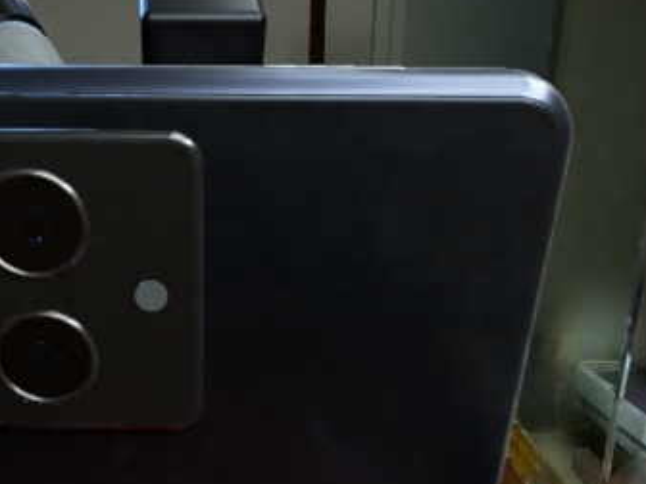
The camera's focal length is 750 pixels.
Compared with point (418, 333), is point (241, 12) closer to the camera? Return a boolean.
false

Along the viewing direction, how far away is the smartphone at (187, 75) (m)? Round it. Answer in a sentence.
From the viewpoint of this photo, the smartphone at (187, 75) is 0.08 metres away.

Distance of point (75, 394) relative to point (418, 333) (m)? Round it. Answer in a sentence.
The Euclidean distance from point (418, 333) to point (75, 394) measures 0.04 metres.

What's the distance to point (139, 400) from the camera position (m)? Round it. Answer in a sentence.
From the viewpoint of this photo, point (139, 400) is 0.09 metres away.

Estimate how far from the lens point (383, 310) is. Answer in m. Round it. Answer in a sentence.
In camera coordinates, point (383, 310) has a depth of 0.09 metres.

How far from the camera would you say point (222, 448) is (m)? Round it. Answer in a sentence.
Along the camera's viewing axis, point (222, 448) is 0.09 metres out.

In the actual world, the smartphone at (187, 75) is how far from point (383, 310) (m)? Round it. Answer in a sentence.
The smartphone at (187, 75) and point (383, 310) are 0.03 metres apart.

